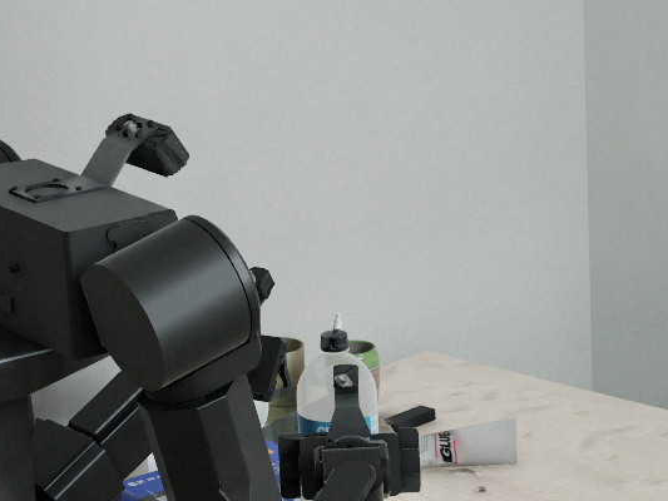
Tell me if the grey glue tube at pixel (485, 440) is nearer to the camera than 7 metres. Yes.
Tell me if the spot at (9, 346) is nearer to the camera than 3.7 metres. Yes.
Tell me if the spot at (639, 388) is nearer to the camera than 6 metres. Yes.
Tell me if the spot at (275, 362) is nearer to the camera than 1 metre. No.
Tell me if the spot at (277, 350) is nearer to the camera than 6 metres. Yes.
Tell me if the spot at (93, 464) is nearer to the camera than 4 metres. Yes.
